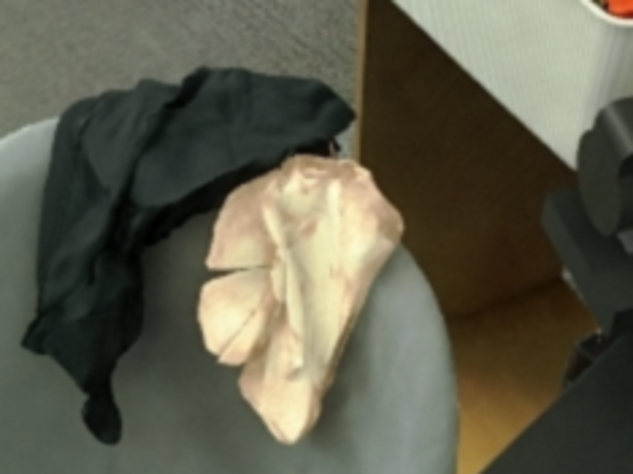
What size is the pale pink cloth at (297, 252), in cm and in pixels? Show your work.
Real size: about 17.3 cm
Opposite edges: (238, 381), (340, 160)
Apparent size = sqrt((340 - 238)^2 + (381 - 160)^2) = 243 px
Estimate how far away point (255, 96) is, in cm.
106.4
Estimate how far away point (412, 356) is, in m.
1.042
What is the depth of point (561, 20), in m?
1.190
